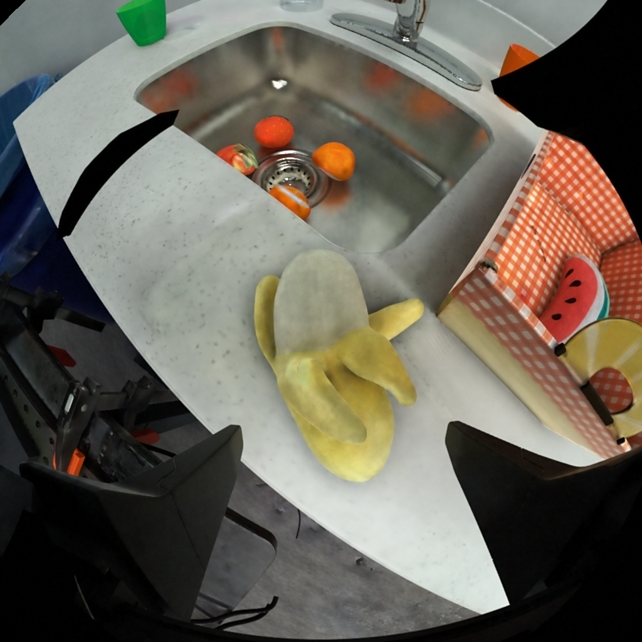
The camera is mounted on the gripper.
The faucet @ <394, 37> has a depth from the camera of 26.7 cm.
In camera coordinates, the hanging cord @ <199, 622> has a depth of 15.6 cm.
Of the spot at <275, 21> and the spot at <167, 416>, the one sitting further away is the spot at <167, 416>.
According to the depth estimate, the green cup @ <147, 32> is 24.2 cm from the camera.
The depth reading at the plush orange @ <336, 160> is 34.0 cm.
